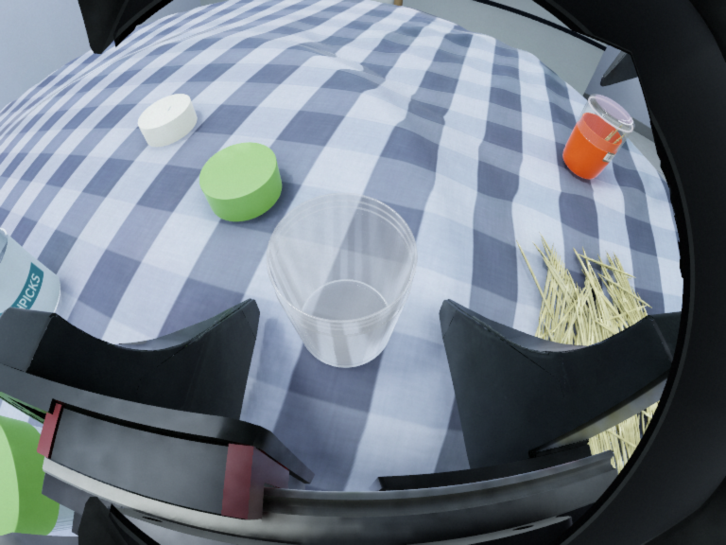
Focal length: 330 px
Q1. Say the depth of the clear jar at pixel [342, 252].
A1. About 0.149 m

Q2. Of the spot at [447, 377] and the spot at [120, 183], which has the smaller depth?
A2. The spot at [447, 377]

Q3. Need depth of the white lid at pixel [179, 110] from the camera.
A3. About 0.219 m

Q4. Need depth of the spot at [544, 447] from the camera.
A4. About 0.066 m

Q5. Length of the straight line joining the spot at [447, 377] and the clear jar at pixel [342, 252]?
A5. About 0.079 m

